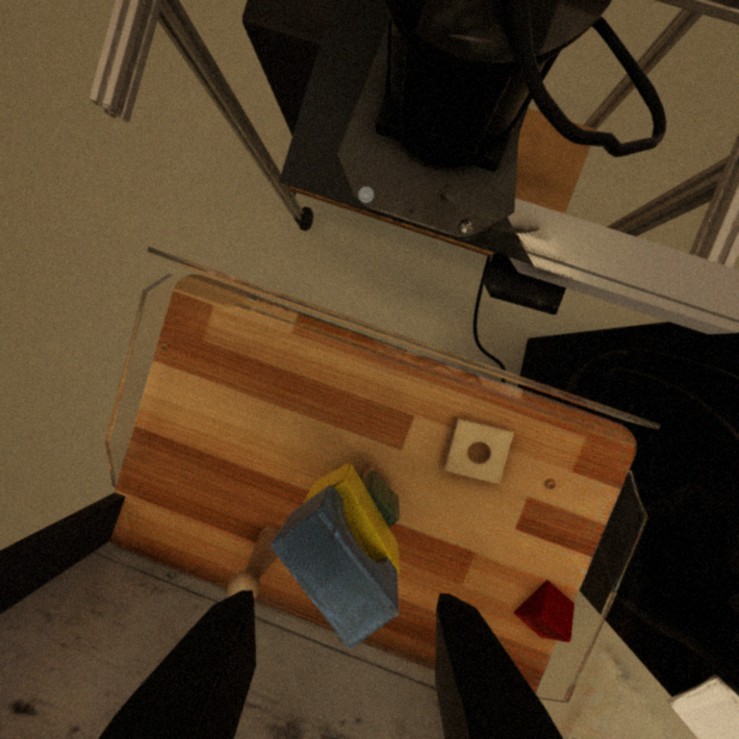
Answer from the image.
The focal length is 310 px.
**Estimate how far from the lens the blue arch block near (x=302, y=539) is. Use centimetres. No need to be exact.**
14 centimetres.

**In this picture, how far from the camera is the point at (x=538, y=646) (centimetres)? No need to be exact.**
25 centimetres.

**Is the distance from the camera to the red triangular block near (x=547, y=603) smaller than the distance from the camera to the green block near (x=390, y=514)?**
No.

